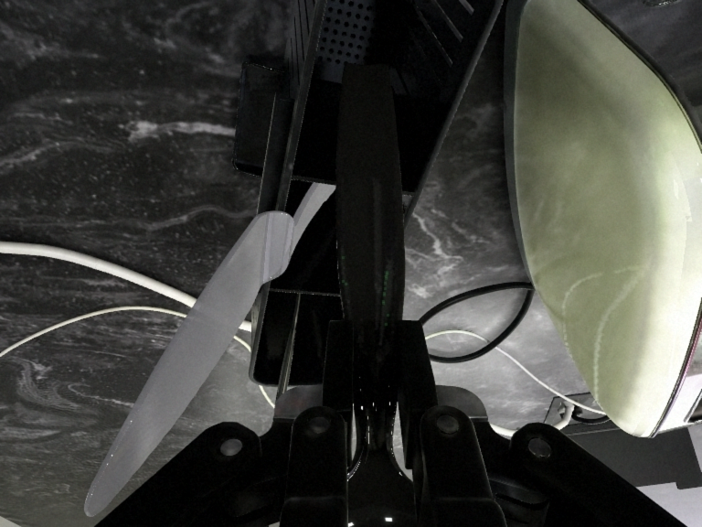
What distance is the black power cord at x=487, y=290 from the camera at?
Around 42 cm

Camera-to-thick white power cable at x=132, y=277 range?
Around 38 cm

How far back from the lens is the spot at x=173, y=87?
Around 29 cm

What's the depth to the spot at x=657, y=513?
Around 9 cm

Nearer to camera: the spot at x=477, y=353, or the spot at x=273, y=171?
The spot at x=273, y=171

